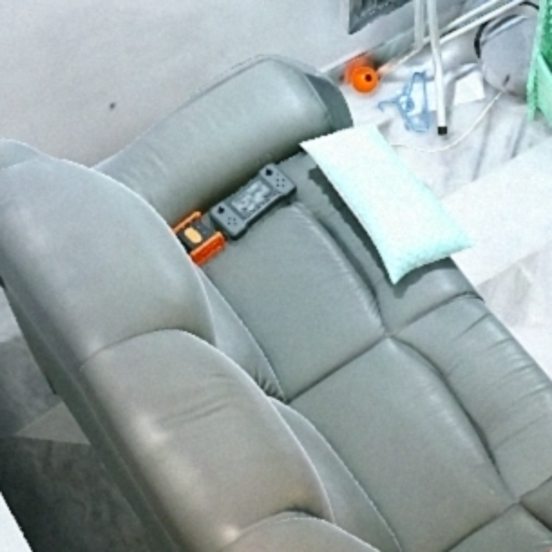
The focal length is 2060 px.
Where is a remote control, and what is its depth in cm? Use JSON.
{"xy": [239, 223], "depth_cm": 504.7}
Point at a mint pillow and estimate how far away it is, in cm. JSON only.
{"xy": [411, 209], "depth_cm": 496.6}
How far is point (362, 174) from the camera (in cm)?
499.1
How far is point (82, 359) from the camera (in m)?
4.277
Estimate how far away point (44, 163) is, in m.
4.556
